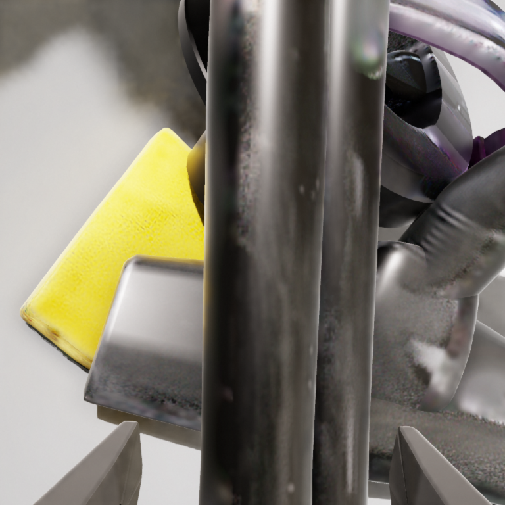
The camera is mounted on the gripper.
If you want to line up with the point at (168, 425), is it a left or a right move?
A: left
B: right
A
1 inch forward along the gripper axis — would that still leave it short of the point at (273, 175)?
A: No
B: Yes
B
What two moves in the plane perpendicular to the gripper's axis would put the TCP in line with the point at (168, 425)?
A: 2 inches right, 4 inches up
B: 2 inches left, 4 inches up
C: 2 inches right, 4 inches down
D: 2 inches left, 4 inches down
D
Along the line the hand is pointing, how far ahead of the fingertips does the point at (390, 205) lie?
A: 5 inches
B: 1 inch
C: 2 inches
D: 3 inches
A
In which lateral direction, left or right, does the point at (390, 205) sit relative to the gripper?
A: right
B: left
A
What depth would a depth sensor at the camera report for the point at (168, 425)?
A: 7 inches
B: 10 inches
B
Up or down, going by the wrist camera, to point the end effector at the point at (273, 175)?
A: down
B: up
B
